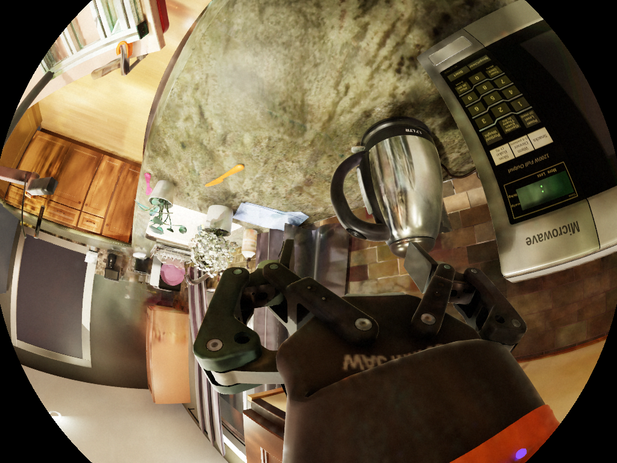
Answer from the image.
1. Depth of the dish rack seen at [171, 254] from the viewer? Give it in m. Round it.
1.35 m
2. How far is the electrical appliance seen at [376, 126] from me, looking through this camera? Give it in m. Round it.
0.36 m
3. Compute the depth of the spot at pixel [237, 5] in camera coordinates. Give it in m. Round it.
0.16 m
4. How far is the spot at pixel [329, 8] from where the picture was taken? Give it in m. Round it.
0.17 m
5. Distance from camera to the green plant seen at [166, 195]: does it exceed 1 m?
No
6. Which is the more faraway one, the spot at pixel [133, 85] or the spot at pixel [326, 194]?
The spot at pixel [133, 85]
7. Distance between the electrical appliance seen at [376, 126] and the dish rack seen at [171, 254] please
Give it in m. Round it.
1.53 m
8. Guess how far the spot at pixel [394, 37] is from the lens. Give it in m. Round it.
0.20 m
